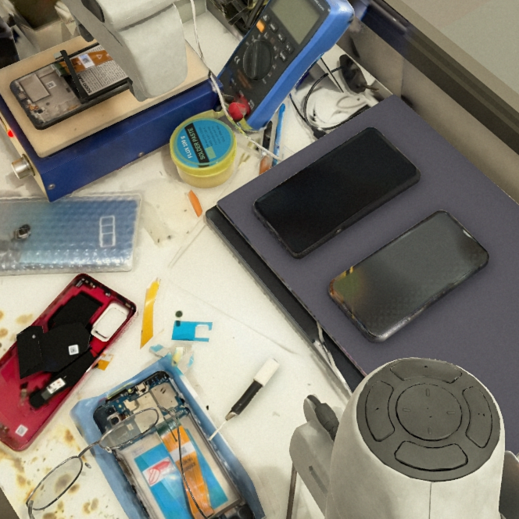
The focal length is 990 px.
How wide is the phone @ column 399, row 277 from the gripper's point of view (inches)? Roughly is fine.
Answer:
3
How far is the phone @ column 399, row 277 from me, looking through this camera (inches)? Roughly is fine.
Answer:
36
